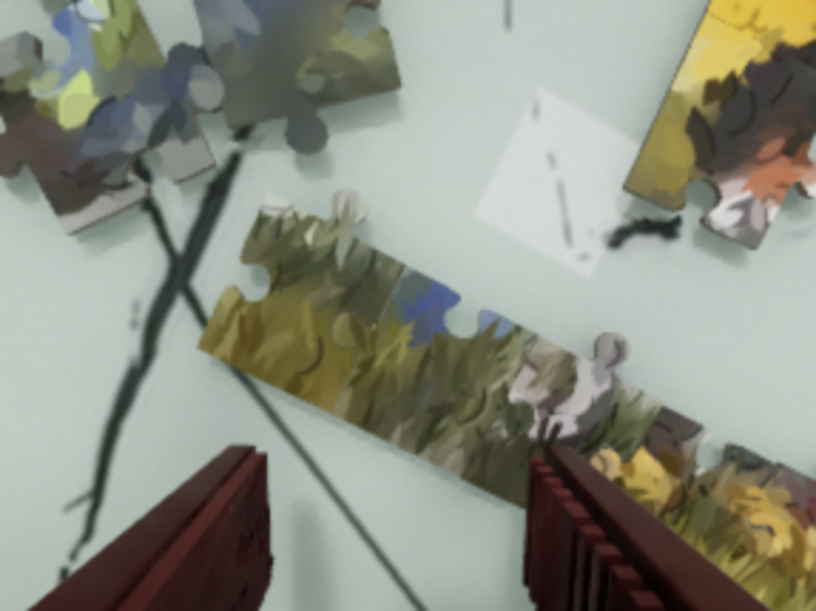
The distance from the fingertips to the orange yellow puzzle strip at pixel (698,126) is 8.5 cm.
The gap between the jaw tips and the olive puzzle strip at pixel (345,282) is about 4.3 cm.
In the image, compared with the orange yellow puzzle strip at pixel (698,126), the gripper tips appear lower.
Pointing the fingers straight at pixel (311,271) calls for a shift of 1.6 cm to the left and 3.7 cm up.
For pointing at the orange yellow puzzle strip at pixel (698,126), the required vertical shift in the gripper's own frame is up.
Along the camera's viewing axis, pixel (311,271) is 9.4 cm out.
